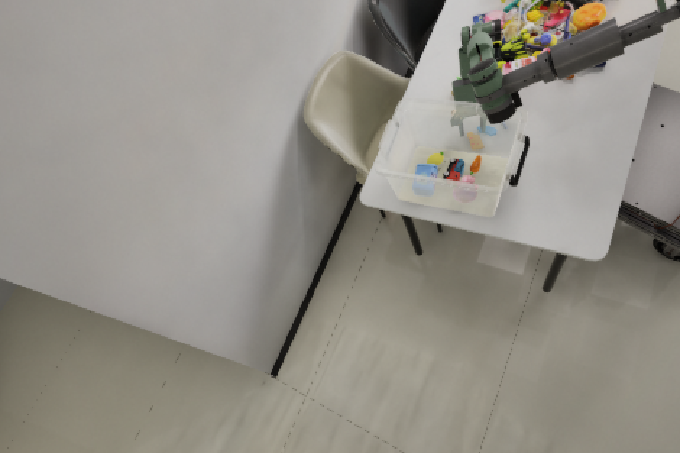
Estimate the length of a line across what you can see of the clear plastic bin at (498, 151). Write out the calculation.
Real span ≈ 42.7 cm
Opposite edges: (382, 138), (523, 166)
Span in pixels = sqrt((523 - 382)^2 + (166 - 138)^2) = 144 px
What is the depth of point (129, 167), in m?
1.118
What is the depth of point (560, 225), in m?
1.272
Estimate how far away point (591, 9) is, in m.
1.475
